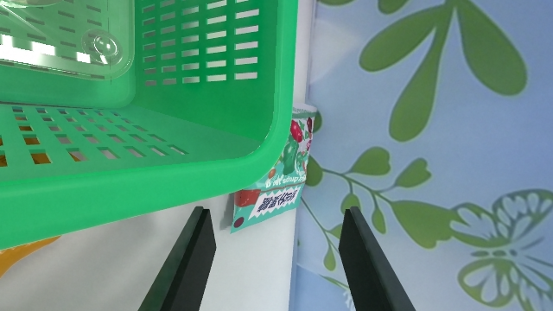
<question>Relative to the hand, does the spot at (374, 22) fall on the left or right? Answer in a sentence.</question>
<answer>The spot at (374, 22) is positioned to the gripper's right.</answer>
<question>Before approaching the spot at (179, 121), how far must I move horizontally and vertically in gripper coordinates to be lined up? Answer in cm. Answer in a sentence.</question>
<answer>The alignment correction needed for the spot at (179, 121) in the gripper's own frame is 5.3 cm left and 4.7 cm up.</answer>
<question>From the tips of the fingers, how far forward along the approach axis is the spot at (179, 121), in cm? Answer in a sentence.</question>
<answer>Measured along the approach axis, the fingertips are short of the spot at (179, 121) by 3.2 cm.</answer>
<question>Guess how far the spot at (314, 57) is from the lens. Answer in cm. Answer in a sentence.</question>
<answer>The distance from the camera to the spot at (314, 57) is 30.2 cm.</answer>
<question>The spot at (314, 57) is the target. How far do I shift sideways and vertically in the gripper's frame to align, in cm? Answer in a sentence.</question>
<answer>The sideways and vertical offset from the gripper's axis to the spot at (314, 57) is 5.0 cm right and 6.2 cm up.</answer>
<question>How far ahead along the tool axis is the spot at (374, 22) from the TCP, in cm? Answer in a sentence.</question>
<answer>The forward distance from the fingertips along the gripper's axis to the spot at (374, 22) is 20.6 cm.</answer>
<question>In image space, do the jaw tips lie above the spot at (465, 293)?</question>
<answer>Yes.</answer>
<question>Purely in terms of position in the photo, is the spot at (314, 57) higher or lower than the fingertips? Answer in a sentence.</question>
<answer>In the photo, the spot at (314, 57) appears higher than the fingertips.</answer>
